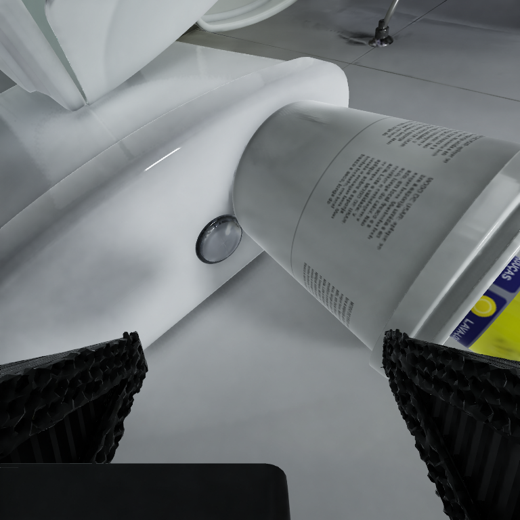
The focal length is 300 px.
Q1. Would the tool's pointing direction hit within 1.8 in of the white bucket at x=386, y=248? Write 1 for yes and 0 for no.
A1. 0

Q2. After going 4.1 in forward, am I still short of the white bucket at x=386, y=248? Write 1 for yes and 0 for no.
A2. 0

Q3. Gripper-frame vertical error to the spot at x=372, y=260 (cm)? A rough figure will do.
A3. It's 2 cm up.

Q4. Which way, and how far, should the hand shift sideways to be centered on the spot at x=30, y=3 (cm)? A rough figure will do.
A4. Maybe 21 cm to the left.

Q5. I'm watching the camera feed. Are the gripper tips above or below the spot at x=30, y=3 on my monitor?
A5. The gripper tips appear below the spot at x=30, y=3 in the picture.

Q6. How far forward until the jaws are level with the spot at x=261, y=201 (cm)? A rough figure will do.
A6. Approximately 12 cm.

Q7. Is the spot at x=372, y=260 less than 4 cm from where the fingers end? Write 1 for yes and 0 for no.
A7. 0

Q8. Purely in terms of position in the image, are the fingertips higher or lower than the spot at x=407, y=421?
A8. In the image, the fingertips appear higher than the spot at x=407, y=421.

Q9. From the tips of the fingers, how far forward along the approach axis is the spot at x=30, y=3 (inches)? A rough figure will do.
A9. Looks like 8 in.

